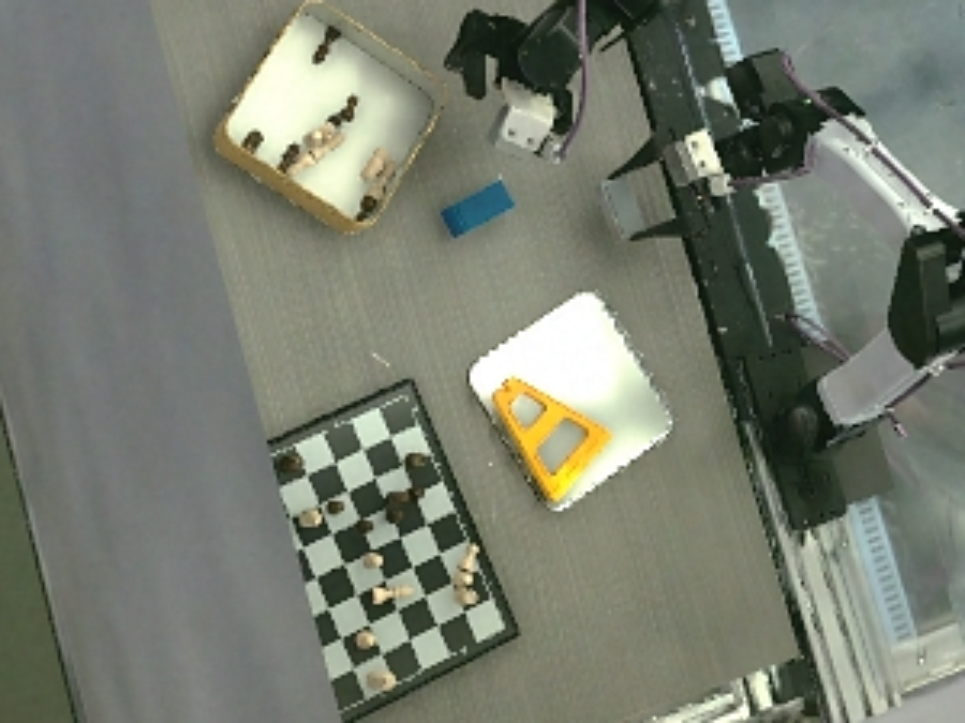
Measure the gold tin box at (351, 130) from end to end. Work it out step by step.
Real span ≈ 19.4 cm
Endpoints: (254, 67), (408, 167)
Span in the image = √((408 − 254)² + (167 − 67)²) = 184 px
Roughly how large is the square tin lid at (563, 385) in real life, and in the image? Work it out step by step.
Real span ≈ 18.3 cm
Endpoints: (525, 327), (619, 471)
Span in the image = √((619 − 525)² + (471 − 327)²) = 172 px
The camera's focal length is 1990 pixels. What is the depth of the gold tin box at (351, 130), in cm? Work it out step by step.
Distance from the camera = focal length × real span / span in the image = 1990 × 19.4 / 184 = 209.8 cm
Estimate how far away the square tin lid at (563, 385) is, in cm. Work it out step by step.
Distance from the camera = focal length × real span / span in the image = 1990 × 18.3 / 172 = 211.7 cm
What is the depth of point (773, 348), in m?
2.191
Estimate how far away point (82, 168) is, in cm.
134.8
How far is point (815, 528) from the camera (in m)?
2.197
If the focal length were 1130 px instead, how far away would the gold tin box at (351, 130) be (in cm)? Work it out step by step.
Distance from the camera = focal length × real span / span in the image = 1130 × 19.4 / 184 = 119.1 cm
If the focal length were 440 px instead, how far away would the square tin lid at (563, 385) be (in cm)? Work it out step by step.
Distance from the camera = focal length × real span / span in the image = 440 × 18.3 / 172 = 46.8 cm
